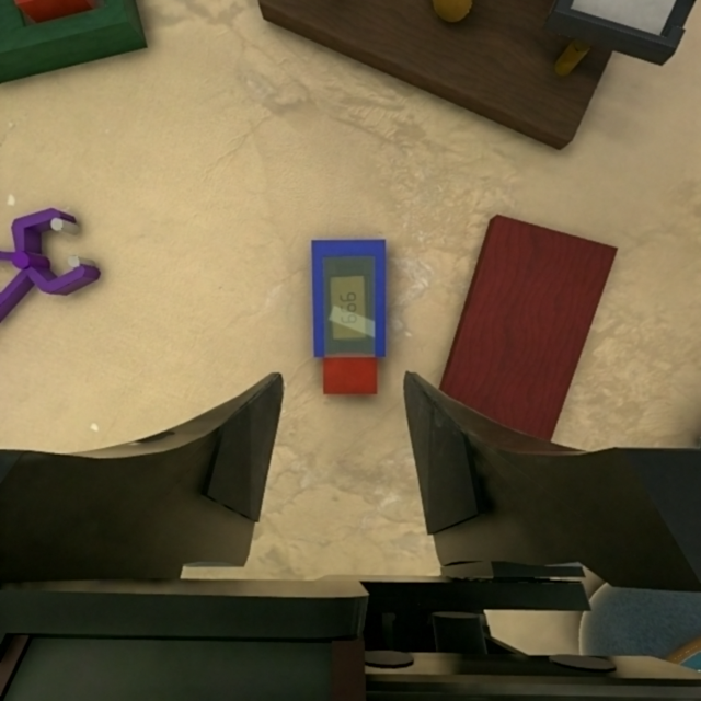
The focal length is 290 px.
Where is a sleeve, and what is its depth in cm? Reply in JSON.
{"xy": [349, 311], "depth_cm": 18.1}
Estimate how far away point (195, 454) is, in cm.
7.0
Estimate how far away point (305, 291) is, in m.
0.20
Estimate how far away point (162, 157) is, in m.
0.19
